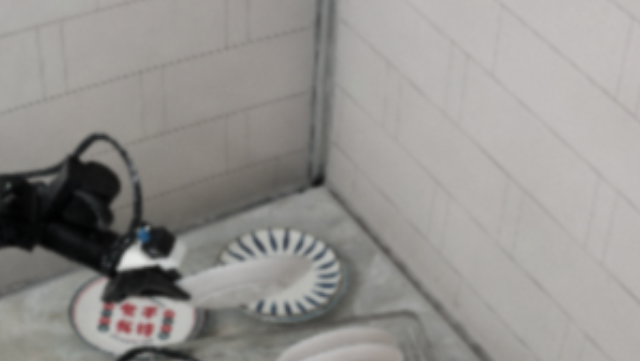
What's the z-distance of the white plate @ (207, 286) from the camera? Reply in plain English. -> The z-distance from the camera to the white plate @ (207, 286) is 1.89 metres.
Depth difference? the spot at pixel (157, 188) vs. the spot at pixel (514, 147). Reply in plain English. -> The depth offset of the spot at pixel (157, 188) relative to the spot at pixel (514, 147) is 0.39 metres.
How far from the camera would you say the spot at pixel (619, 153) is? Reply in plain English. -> The distance from the camera to the spot at pixel (619, 153) is 1.87 metres.
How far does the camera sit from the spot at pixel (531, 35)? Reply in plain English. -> From where the picture was taken, the spot at pixel (531, 35) is about 1.96 metres away.
